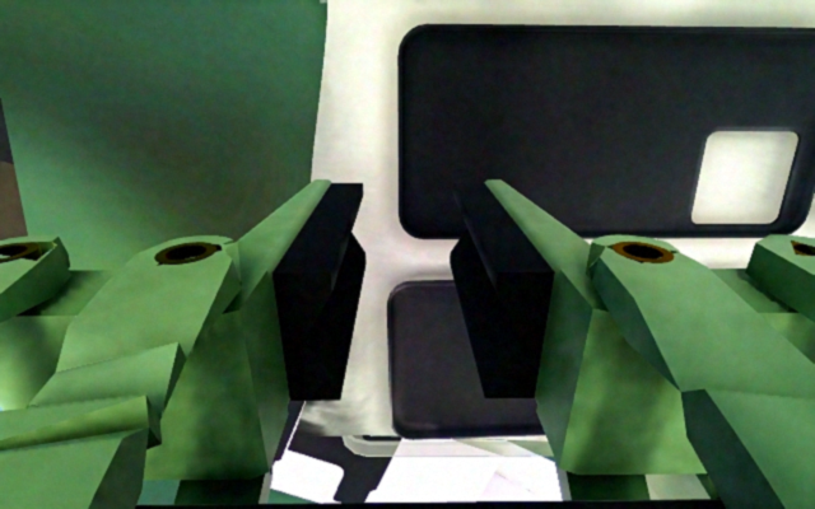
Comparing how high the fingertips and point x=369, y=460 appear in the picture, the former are higher.
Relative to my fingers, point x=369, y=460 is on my left.
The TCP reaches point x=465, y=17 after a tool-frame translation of 0.023 meters right, 0.055 meters up and 0.083 meters forward.
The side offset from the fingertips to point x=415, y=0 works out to 0.004 meters right.
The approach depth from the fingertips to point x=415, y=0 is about 0.081 meters.
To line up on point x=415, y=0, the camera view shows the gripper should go up.
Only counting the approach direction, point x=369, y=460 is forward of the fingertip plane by 0.098 meters.
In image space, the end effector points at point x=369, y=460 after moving down.
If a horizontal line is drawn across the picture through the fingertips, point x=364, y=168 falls above it.
